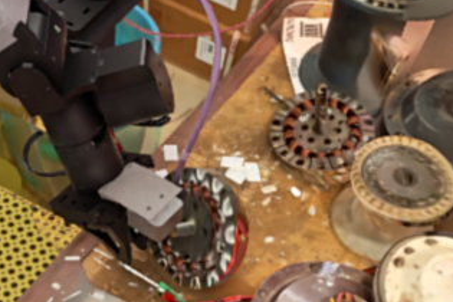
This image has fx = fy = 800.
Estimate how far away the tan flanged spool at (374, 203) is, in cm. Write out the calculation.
Actual size ≈ 15.2 cm
Opposite edges: (332, 231), (444, 157)
Size in the image = sqrt((444 - 332)^2 + (231 - 157)^2) = 134 px
Depth = focal length * actual size / size in the image = 800 * 15.2 / 134 = 90.7 cm
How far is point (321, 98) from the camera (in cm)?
94.5
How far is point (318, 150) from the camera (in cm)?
100.6
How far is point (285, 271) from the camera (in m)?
0.864
